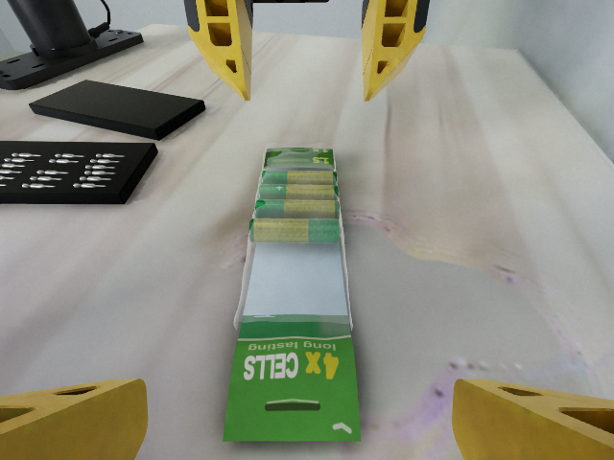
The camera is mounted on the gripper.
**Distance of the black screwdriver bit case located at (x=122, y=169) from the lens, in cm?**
20.3

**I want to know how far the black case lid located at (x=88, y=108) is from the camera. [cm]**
26.2

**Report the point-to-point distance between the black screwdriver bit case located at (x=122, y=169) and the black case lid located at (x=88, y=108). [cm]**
11.2

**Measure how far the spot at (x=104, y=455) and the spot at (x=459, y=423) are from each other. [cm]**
7.3

